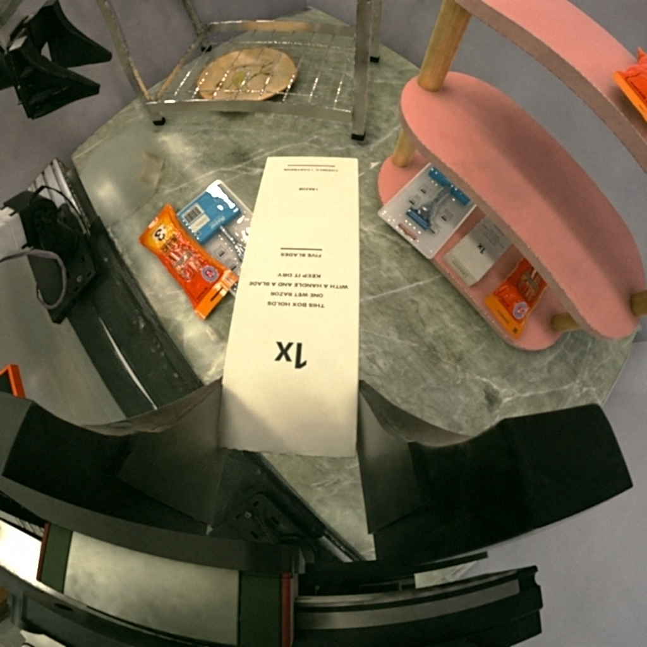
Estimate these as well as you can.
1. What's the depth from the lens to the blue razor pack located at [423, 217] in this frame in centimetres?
42.3
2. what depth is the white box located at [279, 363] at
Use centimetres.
12.9
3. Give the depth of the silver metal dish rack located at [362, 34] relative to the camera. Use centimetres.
29.0
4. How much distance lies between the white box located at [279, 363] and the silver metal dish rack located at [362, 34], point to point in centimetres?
42.0
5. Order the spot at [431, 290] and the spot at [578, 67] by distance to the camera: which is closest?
spot at [578, 67]
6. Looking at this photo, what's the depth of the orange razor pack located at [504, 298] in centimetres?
41.3
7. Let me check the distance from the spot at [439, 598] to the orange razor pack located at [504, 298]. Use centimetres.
46.6
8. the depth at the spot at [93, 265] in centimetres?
40.5
